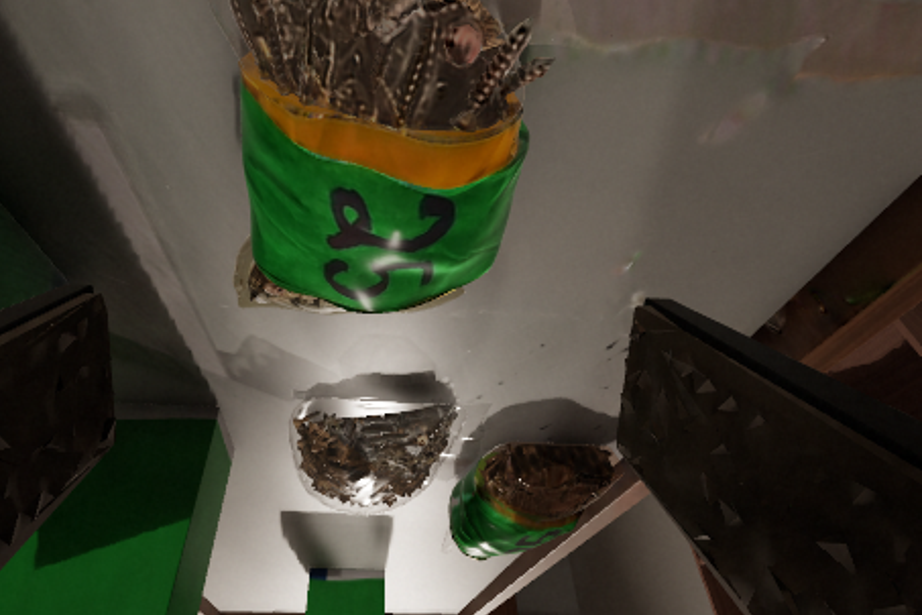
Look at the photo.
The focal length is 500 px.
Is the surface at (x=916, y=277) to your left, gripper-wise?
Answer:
No.
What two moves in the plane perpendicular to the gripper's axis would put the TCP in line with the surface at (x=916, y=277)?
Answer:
Right: 18.7 centimetres; down: 1.0 centimetres.
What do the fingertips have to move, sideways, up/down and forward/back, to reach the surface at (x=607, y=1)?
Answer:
Right: 5.9 centimetres; up: 7.1 centimetres; forward: 6.3 centimetres.
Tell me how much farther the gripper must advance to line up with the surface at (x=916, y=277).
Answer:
9.0 centimetres.
